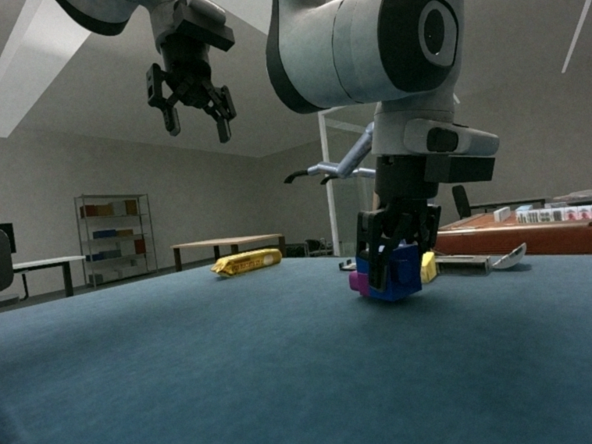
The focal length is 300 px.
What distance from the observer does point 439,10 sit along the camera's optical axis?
24.2cm

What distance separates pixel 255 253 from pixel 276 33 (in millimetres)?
558

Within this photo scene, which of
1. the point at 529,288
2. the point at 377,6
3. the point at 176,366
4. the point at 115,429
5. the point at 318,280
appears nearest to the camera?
the point at 115,429

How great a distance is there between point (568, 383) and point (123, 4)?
677 mm

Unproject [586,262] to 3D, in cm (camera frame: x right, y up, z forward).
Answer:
(46.9, -6.6, 48.0)

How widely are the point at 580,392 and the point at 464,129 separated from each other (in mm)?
217

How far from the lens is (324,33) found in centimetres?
26.5

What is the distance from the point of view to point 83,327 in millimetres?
452

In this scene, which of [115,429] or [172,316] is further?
[172,316]

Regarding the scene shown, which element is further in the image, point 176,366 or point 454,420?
point 176,366

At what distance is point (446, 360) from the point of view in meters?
0.24

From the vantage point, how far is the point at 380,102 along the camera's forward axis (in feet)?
1.12

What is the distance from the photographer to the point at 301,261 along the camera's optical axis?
0.87 meters

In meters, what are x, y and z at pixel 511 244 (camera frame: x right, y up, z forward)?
(0.722, -0.077, 1.002)

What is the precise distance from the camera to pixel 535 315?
302 mm

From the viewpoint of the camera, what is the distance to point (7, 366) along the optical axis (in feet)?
1.09

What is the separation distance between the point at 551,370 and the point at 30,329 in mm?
663

